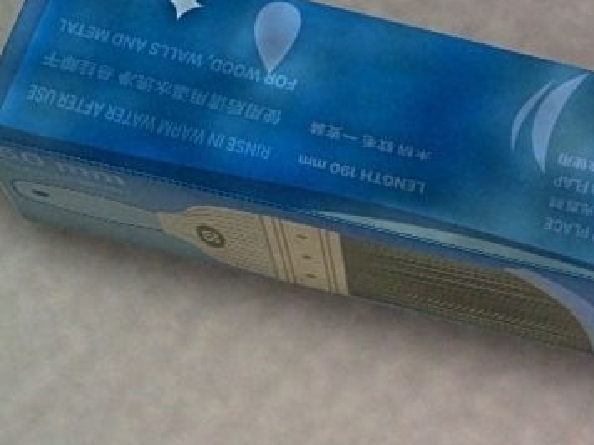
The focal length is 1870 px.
The distance separating the surface at (434,86) and the surface at (308,149) is roughly 2.8 cm.
The depth at the surface at (434,86) is 37.8 cm.
The image puts the surface at (225,184) at a depth of 37.4 cm.
